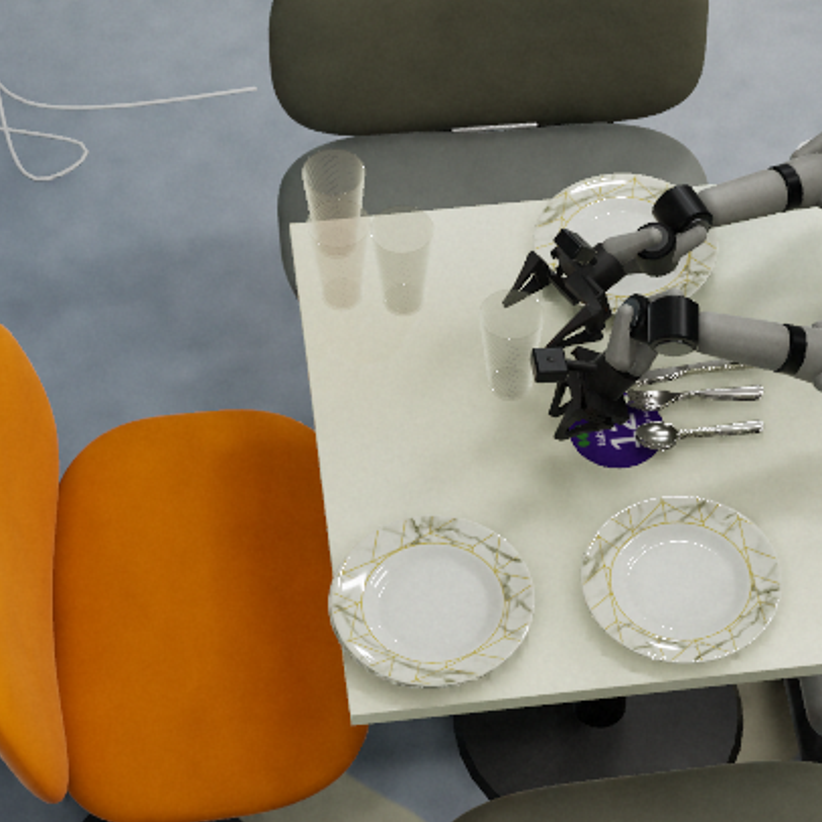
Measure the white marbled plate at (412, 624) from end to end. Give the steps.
Physical size ≈ 25.4 cm
Endpoints: (330, 600), (534, 600)
Size in pixels = 534 − 330 = 204 px
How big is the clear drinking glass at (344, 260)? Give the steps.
Physical size ≈ 15.3 cm
Endpoints: (334, 200), (352, 307)
Size in pixels = √((352 − 334)² + (307 − 200)²) = 109 px
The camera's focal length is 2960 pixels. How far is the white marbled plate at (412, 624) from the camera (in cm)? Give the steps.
Distance = focal length × physical size ÷ size in pixels = 2960 × 25.4 ÷ 204 = 368.5 cm
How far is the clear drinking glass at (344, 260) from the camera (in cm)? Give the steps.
Distance = focal length × physical size ÷ size in pixels = 2960 × 15.3 ÷ 109 = 415.5 cm
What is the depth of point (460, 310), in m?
3.993
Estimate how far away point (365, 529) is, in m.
3.769
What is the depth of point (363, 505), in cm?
379.2
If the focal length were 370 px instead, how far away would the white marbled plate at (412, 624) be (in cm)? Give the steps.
Distance = focal length × physical size ÷ size in pixels = 370 × 25.4 ÷ 204 = 46.1 cm
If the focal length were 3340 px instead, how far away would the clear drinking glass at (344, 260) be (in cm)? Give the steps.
Distance = focal length × physical size ÷ size in pixels = 3340 × 15.3 ÷ 109 = 468.8 cm
